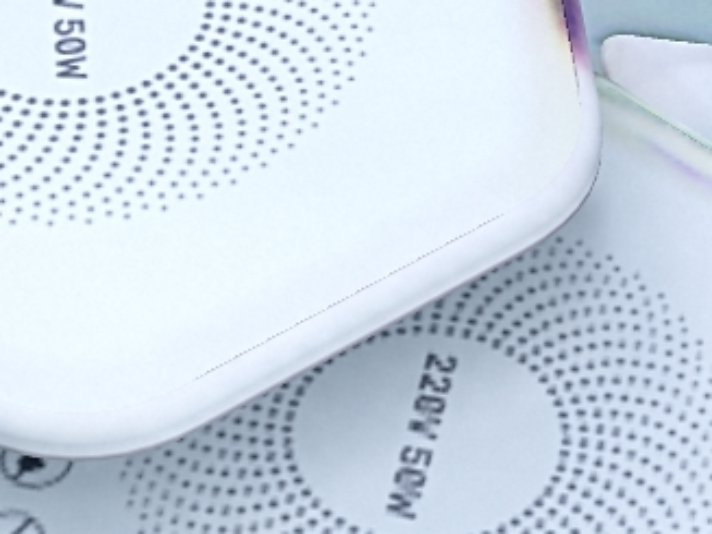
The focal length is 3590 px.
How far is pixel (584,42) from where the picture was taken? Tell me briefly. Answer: Roughly 33.2 inches from the viewpoint.
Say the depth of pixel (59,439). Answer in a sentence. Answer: The camera is 30.2 inches from pixel (59,439).
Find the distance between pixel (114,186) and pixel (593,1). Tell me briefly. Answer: ~10.2 inches
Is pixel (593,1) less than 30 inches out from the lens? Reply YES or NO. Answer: NO
